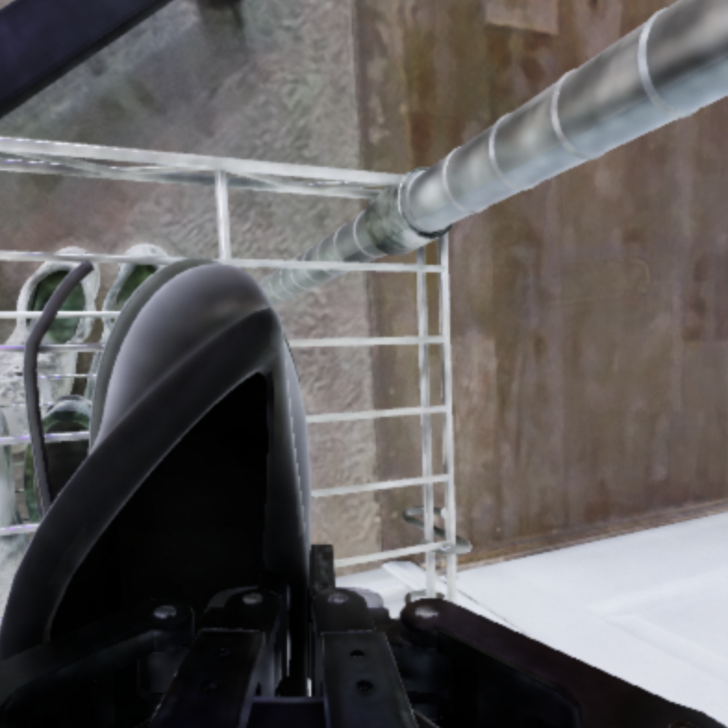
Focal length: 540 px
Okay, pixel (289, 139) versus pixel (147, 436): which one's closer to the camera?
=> pixel (147, 436)
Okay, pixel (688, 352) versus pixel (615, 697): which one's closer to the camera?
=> pixel (615, 697)
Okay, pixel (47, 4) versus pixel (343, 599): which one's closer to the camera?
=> pixel (343, 599)
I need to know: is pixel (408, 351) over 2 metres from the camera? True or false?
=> false
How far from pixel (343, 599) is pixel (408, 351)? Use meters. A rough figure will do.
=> 0.80 metres
